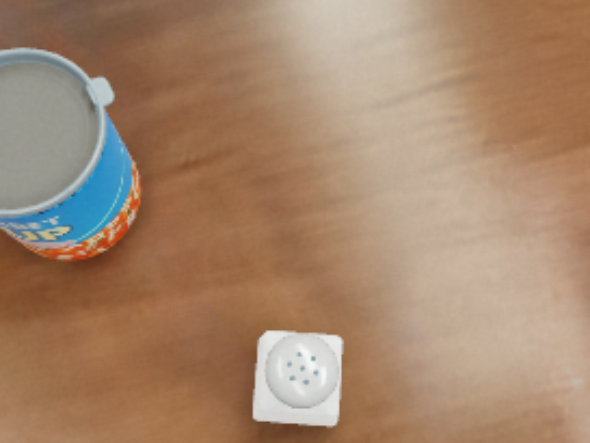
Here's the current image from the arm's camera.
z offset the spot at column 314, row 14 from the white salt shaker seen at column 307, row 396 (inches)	5
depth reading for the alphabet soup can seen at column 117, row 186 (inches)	12
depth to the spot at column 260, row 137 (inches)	14
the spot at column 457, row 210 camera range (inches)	14
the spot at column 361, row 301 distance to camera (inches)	14
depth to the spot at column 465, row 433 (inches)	13
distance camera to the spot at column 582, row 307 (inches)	14
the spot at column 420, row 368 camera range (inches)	13
